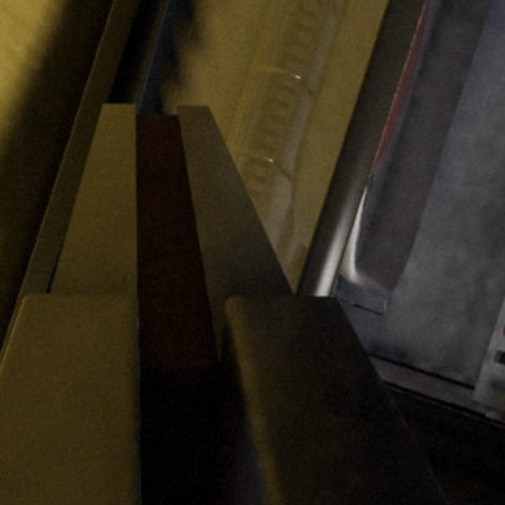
The side-to-side move that centers the gripper on the spot at pixel 452,19 is 5.1 inches to the right.
The spot at pixel 382,226 sits 9.1 inches from the gripper's fingertips.
Counting only the direction the gripper points, the spot at pixel 452,19 is ahead of the jaw tips by 8.7 inches.
